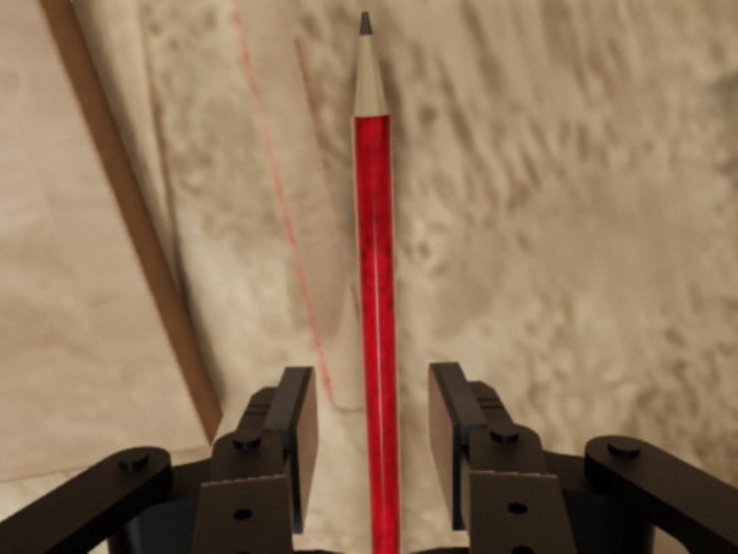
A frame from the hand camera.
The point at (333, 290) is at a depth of 18cm.
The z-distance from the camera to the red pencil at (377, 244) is 16cm.
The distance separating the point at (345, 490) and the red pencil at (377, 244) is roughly 8cm.
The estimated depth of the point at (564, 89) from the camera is 16cm.
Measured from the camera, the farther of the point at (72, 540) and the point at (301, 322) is the point at (301, 322).
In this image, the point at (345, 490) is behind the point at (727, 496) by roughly 10cm.
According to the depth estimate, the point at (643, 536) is 10cm from the camera.
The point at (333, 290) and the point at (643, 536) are 10cm apart.
